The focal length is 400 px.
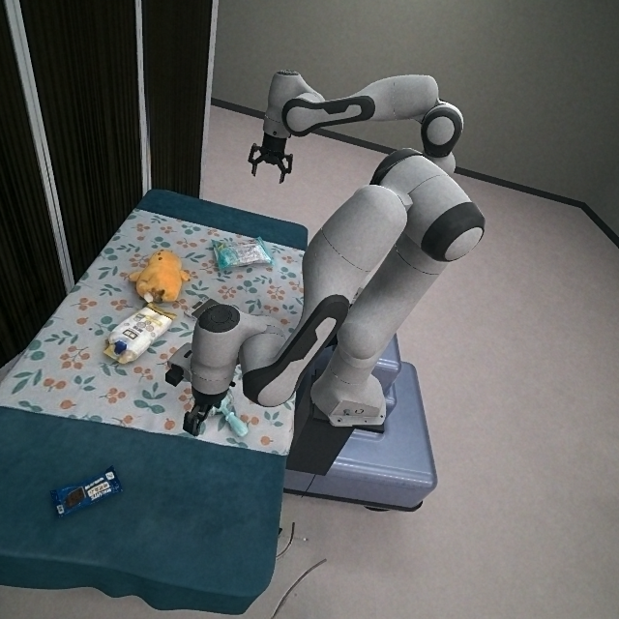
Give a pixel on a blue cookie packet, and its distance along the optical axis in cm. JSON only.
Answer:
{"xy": [100, 486], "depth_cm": 81.5}

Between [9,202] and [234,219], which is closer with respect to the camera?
[9,202]

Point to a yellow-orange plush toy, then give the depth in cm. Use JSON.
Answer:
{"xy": [167, 287], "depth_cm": 122.2}

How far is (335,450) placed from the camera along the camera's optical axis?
1211mm

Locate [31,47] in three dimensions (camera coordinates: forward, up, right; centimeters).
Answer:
(114.4, 75.3, -80.0)

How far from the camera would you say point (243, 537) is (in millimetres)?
836

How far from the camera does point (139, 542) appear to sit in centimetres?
78.4

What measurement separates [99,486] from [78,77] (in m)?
1.30

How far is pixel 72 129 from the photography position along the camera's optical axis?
54.70 inches

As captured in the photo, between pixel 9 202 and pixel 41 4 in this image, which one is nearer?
pixel 41 4

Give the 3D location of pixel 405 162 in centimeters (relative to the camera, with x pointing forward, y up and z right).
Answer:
(64.6, 24.0, 15.7)

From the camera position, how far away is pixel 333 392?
1046 mm

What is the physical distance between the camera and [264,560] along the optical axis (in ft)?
2.67

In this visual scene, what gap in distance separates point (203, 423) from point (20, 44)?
1160mm

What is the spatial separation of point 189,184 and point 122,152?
23.84 inches

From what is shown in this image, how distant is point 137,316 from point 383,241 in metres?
0.81

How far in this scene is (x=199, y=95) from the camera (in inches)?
78.99

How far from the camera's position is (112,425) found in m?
0.94
